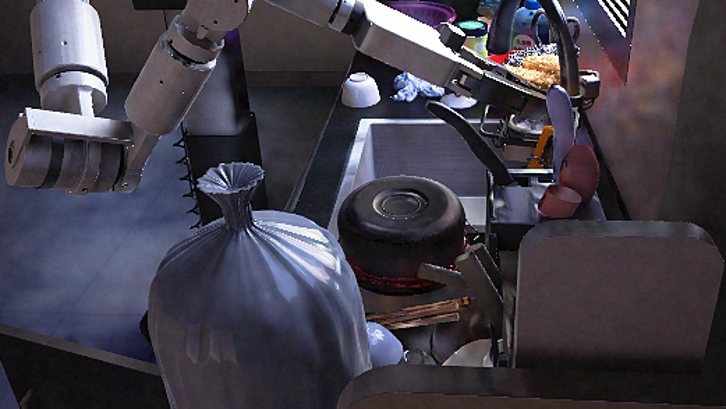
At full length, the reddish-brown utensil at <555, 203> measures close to 3.1 inches.
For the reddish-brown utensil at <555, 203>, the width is 1.6 inches.
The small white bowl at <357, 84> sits 64.9 inches from the camera.
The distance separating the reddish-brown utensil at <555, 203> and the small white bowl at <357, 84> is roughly 41.5 inches.
